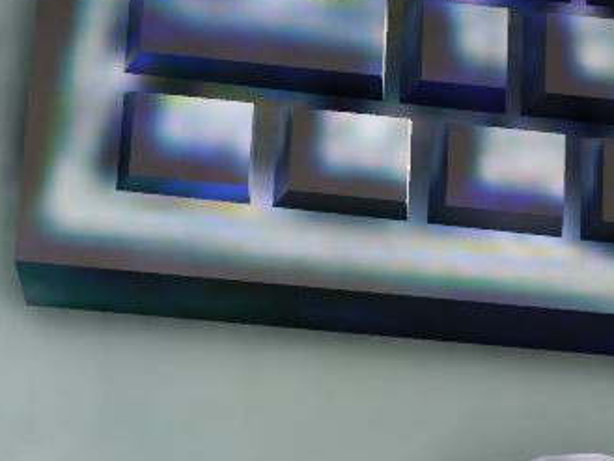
depth from camera for the spot at (x=493, y=398)
(in m)
Answer:
Judging by eye, the spot at (x=493, y=398) is 0.459 m from the camera.
Does the gap between the lens and the spot at (x=196, y=288) exceed 1 m? (yes/no)
Answer:
No.
What's the as-the-crow-flies distance from the spot at (x=234, y=168) to the spot at (x=107, y=148), in m?
Answer:
The Euclidean distance from the spot at (x=234, y=168) to the spot at (x=107, y=148) measures 0.020 m.
What is the distance between the camera and the spot at (x=181, y=221), in m?
Answer:
The distance between the lens and the spot at (x=181, y=221) is 0.448 m.
So how far away from us is the spot at (x=107, y=148) in this picture, in m?
Answer:
Relative to the camera, the spot at (x=107, y=148) sits at a depth of 0.451 m.
